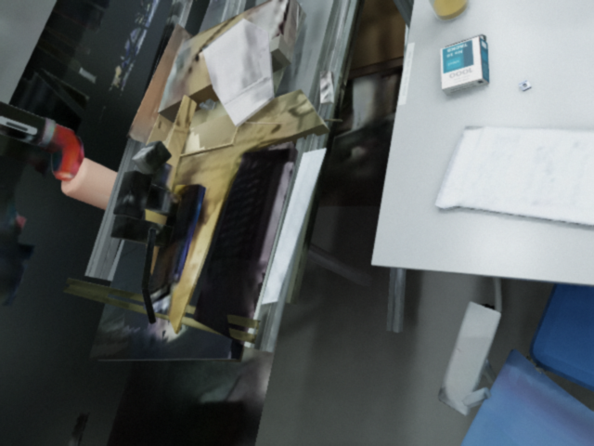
How far does the white rectangular slab near (494, 162) lie from the point of view of this shot?
Answer:
about 557 mm
Is the small teal white box near (458, 56) located more distant from the camera compared to the surface at (231, 47)? Reply YES or NO.
Answer:
NO
What's the range from the camera to the surface at (585, 190)?
Answer:
about 483 mm
For this image, is the camera closer to the surface at (181, 72) or not, when compared with the surface at (553, 183)? Reply YES or NO.
Answer:
NO
The surface at (539, 151) and the surface at (192, 37): which one is nearer to the camera?
Answer:
the surface at (539, 151)
distance from camera to the surface at (259, 43)?
Answer:
about 843 mm
Find the real distance, not the image one, between the surface at (553, 183) and the small teal white box near (458, 56).
Answer:
about 271 mm
